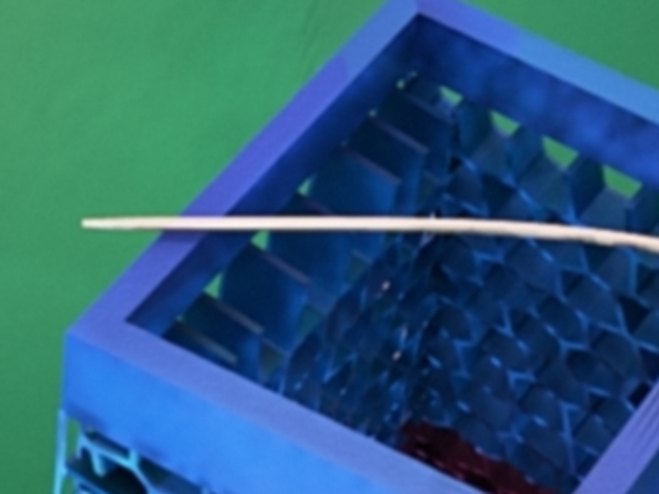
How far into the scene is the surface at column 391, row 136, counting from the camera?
I'd estimate 20.0in.

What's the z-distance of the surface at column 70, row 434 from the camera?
Roughly 25.9in from the viewpoint.

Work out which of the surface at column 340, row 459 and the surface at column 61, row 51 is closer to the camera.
The surface at column 340, row 459 is closer.

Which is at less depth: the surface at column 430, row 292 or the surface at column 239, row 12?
The surface at column 430, row 292, I think.

